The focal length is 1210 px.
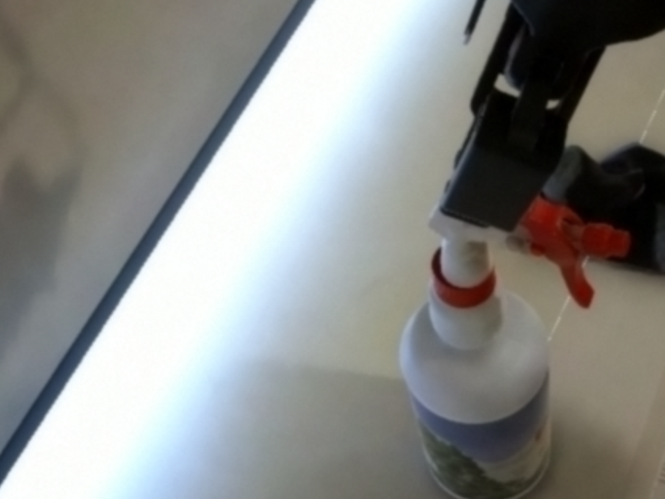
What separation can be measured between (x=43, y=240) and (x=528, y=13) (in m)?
0.498

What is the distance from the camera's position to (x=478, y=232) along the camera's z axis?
57.3 cm

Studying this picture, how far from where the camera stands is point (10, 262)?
77.2 cm

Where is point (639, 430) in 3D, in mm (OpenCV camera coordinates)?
(207, 123, 814)

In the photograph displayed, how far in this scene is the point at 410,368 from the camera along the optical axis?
68.8 centimetres

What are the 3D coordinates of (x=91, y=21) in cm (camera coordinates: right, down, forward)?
(-15.3, -14.5, 77.0)

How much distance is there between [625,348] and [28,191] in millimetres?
420

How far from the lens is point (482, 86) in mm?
418

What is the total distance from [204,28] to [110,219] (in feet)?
0.519

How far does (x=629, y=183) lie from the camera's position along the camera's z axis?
2.820 feet

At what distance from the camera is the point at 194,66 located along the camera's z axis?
35.30 inches

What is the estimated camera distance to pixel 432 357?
2.219 feet

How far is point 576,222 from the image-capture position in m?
0.553

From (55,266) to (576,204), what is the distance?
14.46 inches

